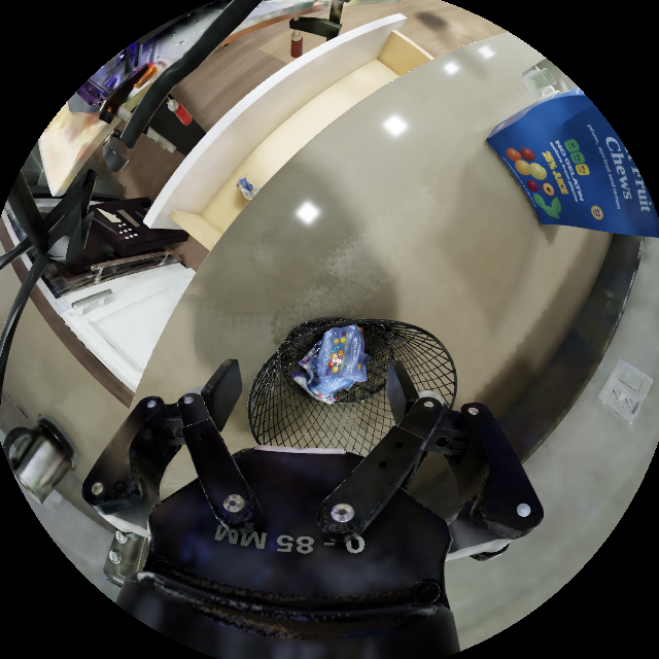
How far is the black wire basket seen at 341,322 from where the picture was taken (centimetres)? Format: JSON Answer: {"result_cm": 17.5}
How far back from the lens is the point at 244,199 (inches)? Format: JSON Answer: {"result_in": 14.7}
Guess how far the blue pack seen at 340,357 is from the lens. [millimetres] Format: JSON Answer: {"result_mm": 270}
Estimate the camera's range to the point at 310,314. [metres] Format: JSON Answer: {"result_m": 0.281}
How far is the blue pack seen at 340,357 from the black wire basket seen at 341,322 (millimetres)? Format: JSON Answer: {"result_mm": 102}
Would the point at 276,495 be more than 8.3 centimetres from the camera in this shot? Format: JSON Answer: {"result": false}
